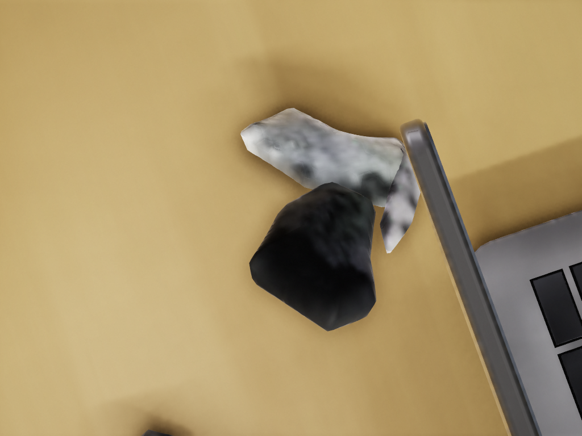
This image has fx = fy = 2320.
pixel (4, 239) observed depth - 25 inches
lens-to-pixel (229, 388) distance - 25 inches
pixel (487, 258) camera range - 24 inches
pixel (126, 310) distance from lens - 25 inches
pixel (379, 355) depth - 25 inches
